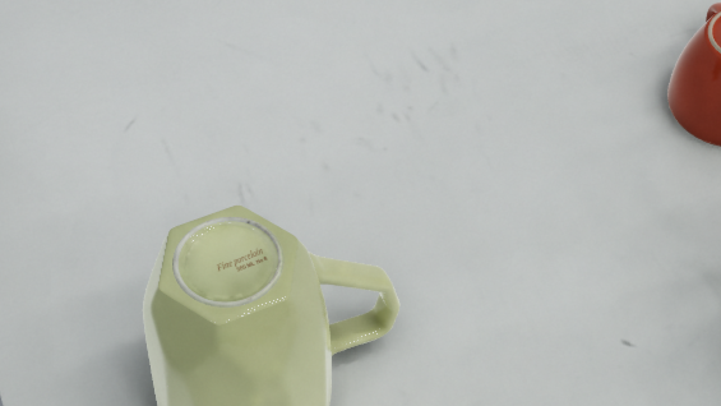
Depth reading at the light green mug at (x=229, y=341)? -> 724 millimeters or so.
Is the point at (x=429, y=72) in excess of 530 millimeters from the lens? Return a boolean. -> true
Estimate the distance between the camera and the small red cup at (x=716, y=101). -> That's 890 millimeters.
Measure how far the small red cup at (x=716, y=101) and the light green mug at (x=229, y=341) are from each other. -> They're about 313 millimeters apart.
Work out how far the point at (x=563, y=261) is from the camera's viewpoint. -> The depth is 870 millimeters.
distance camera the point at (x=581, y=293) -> The camera is 858 millimeters from the point at (x=581, y=293).
